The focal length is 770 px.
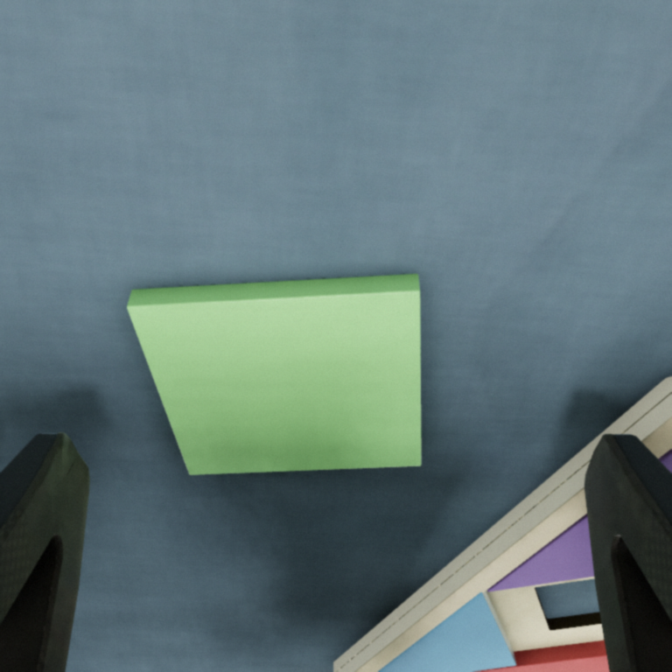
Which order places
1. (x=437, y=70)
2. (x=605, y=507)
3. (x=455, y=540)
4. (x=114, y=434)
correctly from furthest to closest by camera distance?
(x=455, y=540)
(x=114, y=434)
(x=605, y=507)
(x=437, y=70)

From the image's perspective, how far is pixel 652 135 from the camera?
3.81 inches

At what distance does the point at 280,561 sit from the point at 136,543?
32 mm

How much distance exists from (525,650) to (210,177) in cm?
15.5

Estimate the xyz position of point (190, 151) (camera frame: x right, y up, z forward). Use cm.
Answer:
(-1.9, 2.4, 9.9)

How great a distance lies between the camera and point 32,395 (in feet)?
0.440

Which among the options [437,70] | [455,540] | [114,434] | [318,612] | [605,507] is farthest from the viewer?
[318,612]

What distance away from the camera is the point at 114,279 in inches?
4.52

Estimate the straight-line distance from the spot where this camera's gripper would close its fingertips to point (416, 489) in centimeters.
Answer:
3.6

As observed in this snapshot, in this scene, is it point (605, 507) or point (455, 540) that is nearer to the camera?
point (605, 507)

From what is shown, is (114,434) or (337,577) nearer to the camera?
(114,434)

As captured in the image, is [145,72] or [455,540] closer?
[145,72]

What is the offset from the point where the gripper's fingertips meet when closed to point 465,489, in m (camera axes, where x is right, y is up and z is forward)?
(0.025, -0.011, 0.031)

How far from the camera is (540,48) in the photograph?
0.089 meters

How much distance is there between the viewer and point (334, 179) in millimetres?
102

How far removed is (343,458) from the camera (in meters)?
0.139

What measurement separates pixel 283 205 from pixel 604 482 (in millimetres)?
63

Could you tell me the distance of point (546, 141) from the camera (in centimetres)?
9.8

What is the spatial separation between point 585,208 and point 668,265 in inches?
0.68

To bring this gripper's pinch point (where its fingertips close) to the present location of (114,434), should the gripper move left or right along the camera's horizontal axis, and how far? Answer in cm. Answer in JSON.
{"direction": "left", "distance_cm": 4.1}

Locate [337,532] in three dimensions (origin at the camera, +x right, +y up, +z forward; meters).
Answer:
(0.000, -0.042, 0.165)

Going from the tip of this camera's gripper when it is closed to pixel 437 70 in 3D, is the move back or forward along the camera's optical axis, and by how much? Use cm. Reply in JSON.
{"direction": "back", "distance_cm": 3.1}

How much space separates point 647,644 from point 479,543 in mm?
59

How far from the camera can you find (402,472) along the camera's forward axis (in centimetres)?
14.9

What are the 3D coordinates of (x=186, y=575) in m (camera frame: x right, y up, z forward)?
(-0.035, -0.055, 0.179)

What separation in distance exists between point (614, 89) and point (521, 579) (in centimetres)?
10.8

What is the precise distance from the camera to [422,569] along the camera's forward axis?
0.176m
